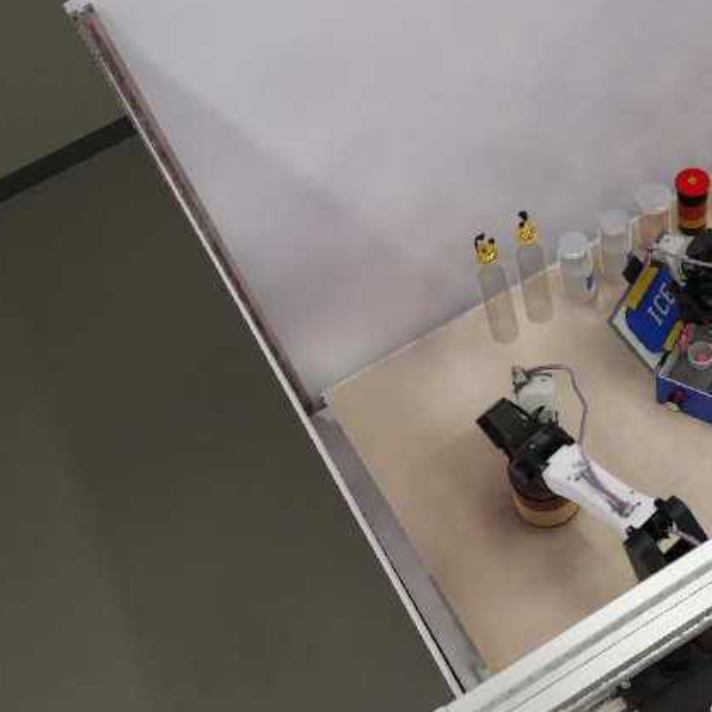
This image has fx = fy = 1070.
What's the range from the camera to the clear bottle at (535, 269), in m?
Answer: Along the camera's viewing axis, the clear bottle at (535, 269) is 1.90 m out.
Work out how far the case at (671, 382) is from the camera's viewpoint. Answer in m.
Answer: Relative to the camera, the case at (671, 382) sits at a depth of 1.80 m.
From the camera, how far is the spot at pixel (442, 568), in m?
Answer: The picture puts the spot at pixel (442, 568) at a depth of 1.82 m.
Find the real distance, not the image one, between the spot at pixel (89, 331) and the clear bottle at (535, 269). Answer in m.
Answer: The clear bottle at (535, 269) lies at a distance from the spot at pixel (89, 331) of about 1.85 m.
